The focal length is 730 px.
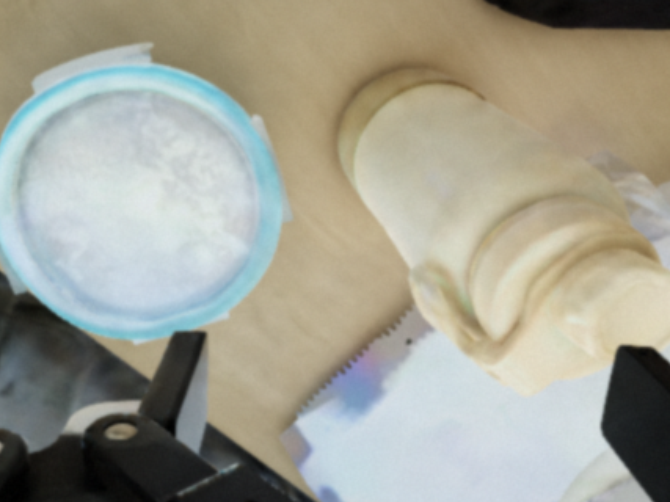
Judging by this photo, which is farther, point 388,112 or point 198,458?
point 388,112

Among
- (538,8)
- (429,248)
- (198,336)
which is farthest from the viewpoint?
(538,8)

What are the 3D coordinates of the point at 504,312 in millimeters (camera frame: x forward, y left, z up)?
(281, -63, -23)

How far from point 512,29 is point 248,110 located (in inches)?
6.90

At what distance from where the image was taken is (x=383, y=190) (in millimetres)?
385

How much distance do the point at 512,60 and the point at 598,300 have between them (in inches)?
10.63

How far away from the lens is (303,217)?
0.50 m

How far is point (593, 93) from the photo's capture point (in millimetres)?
507

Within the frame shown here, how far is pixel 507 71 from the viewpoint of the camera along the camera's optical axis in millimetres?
489

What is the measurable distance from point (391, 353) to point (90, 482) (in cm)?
45.0

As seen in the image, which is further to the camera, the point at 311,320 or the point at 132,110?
the point at 311,320

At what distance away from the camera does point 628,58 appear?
50.1 cm

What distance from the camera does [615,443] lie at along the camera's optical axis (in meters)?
0.16

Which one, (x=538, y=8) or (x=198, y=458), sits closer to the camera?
(x=198, y=458)

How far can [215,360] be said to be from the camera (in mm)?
539

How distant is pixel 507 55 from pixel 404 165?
0.16 meters

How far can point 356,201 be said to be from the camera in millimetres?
507

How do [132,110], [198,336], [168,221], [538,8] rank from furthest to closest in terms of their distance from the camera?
[538,8], [168,221], [132,110], [198,336]

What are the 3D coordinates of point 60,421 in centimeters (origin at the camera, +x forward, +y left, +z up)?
(49.9, 19.4, -12.1)

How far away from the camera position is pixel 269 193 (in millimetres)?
401

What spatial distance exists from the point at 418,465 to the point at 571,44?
1.074 feet

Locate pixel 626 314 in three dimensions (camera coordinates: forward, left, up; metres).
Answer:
(0.263, -0.101, -0.022)

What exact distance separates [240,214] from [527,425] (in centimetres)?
32.3
